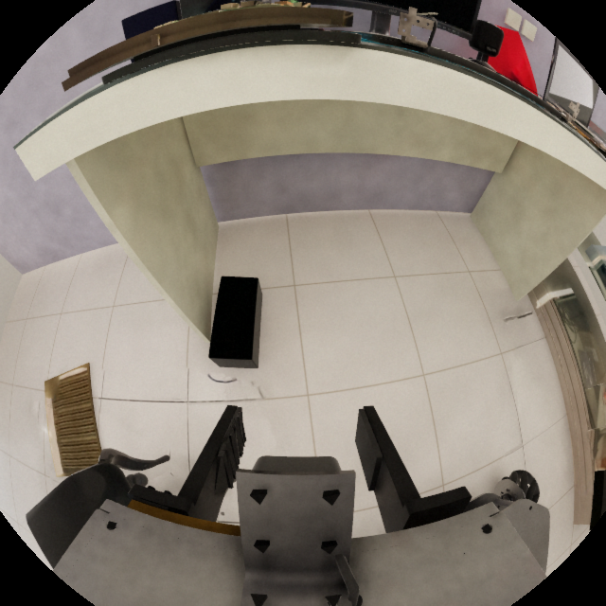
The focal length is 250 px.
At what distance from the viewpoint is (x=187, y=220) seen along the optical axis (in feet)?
2.312

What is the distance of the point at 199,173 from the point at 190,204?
7.30 inches

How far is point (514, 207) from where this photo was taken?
85.6 centimetres

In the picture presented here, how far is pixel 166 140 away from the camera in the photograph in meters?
0.514

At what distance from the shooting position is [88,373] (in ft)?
2.494

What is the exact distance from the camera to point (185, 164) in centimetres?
67.0

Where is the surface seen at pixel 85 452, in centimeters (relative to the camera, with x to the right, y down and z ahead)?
(-85.2, 58.5, 60.5)

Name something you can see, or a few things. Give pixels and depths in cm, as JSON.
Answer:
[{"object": "striped floor mat", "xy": [68, 455], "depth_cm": 58.0}]

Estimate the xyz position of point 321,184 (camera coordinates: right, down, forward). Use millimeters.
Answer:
(81, -519, 1021)

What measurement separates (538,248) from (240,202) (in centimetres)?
137.2

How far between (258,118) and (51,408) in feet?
4.792

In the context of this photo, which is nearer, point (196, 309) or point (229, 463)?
point (229, 463)

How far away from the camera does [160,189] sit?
20.21 inches

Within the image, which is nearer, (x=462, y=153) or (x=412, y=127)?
(x=412, y=127)

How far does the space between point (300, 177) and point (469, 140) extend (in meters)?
0.759

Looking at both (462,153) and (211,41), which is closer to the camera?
(211,41)

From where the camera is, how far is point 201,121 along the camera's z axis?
63.3 centimetres

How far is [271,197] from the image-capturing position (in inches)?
41.51
